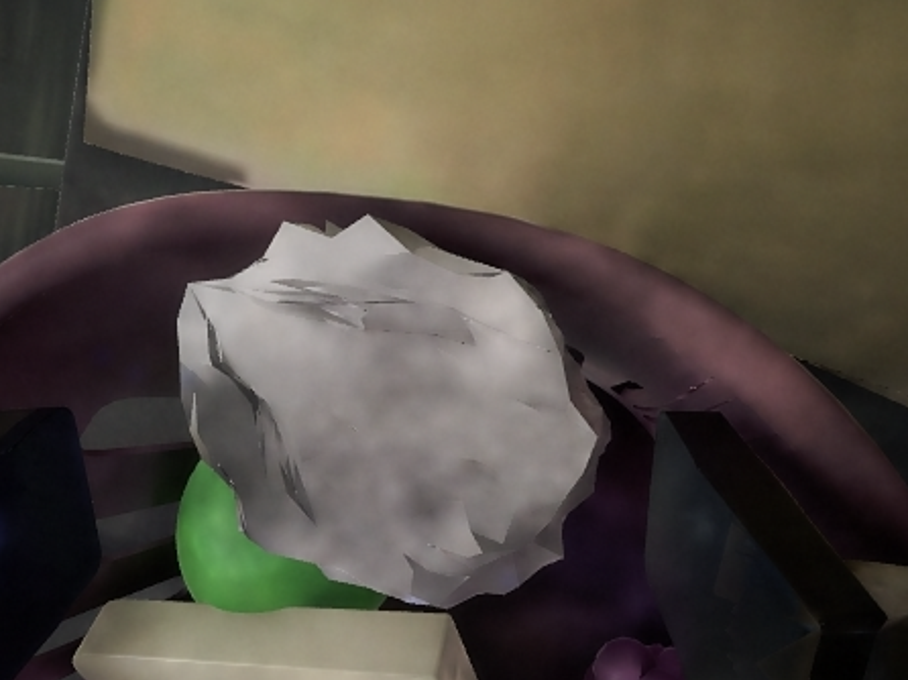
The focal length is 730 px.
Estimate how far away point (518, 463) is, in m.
0.078
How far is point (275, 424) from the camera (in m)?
0.090
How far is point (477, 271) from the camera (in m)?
0.072
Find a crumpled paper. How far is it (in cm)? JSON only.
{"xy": [389, 398], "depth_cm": 8.1}
